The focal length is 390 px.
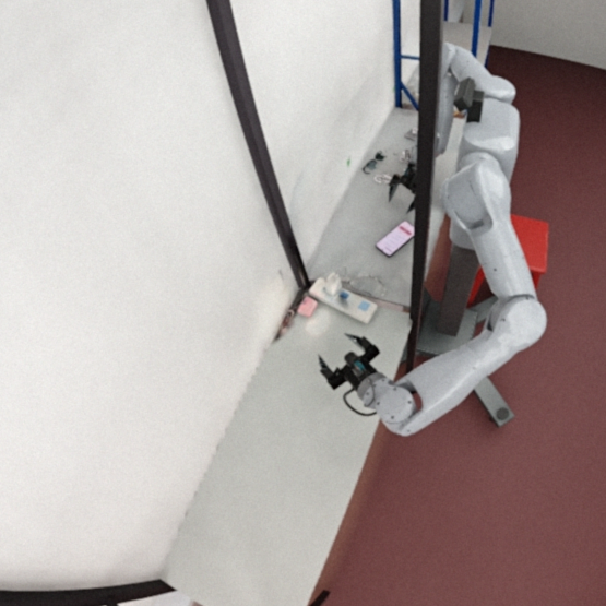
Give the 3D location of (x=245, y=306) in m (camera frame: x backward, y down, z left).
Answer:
(-1.027, 0.011, 0.152)

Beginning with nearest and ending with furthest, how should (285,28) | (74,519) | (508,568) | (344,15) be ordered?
(74,519), (285,28), (344,15), (508,568)

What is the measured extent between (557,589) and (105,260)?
1.989m

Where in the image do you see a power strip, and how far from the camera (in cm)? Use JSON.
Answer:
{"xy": [356, 305], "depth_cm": 119.0}

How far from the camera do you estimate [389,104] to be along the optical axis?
5.367ft

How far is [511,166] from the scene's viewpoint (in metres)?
0.733

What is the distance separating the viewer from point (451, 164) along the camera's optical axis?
1.443 m

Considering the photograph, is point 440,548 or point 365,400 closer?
point 365,400

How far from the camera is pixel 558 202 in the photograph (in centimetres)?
208.7

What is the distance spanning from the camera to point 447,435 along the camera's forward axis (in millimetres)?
1634

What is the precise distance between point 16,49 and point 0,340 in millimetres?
363

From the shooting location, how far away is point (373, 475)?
1.624 m

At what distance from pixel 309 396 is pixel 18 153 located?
0.926m

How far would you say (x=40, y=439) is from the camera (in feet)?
1.726

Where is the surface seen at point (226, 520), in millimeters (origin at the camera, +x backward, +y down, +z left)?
(-972, 609, 232)

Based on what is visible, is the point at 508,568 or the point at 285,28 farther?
the point at 508,568

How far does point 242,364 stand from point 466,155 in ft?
2.642

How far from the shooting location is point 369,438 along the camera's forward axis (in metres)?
1.014
